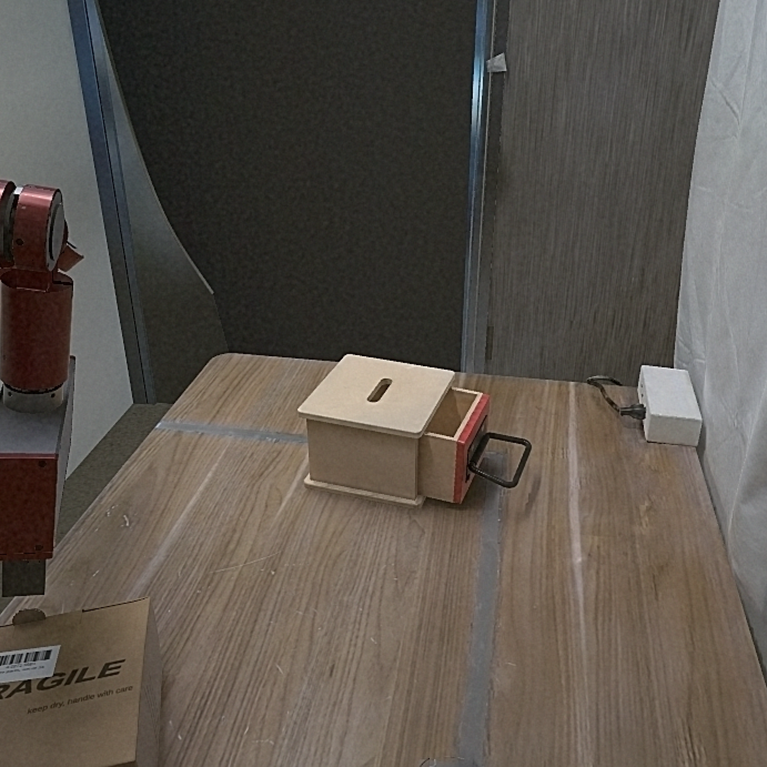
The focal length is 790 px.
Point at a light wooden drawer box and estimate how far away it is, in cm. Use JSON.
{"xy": [366, 426], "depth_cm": 89.3}
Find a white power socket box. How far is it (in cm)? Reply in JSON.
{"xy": [666, 392], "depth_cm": 112.1}
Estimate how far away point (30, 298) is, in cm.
51.5
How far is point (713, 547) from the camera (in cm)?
90.1
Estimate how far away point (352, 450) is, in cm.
92.2
